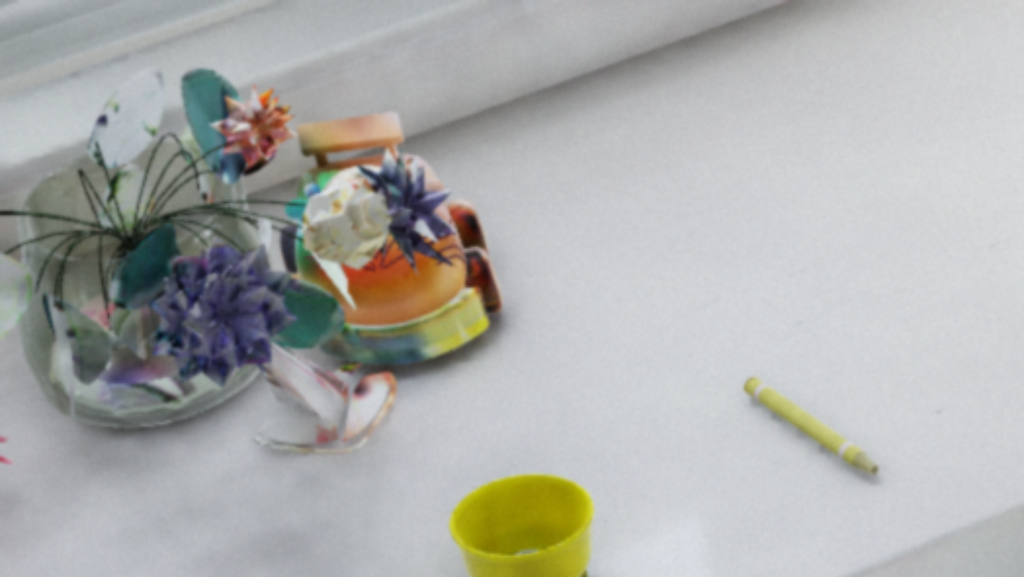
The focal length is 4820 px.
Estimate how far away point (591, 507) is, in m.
1.982
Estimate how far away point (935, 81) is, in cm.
231.2
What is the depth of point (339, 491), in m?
2.072
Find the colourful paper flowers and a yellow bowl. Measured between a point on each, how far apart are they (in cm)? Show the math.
Colourful paper flowers: pixel (157, 304), depth ≈ 200.4 cm
Yellow bowl: pixel (520, 509), depth ≈ 201.1 cm
Offset across the image ≈ 17.3 cm
Depth offset = 201.1 − 200.4 = 0.7 cm
Distance = √(offset across the image² + depth offset²) = √(17.3² + 0.7²) = 17.3 cm
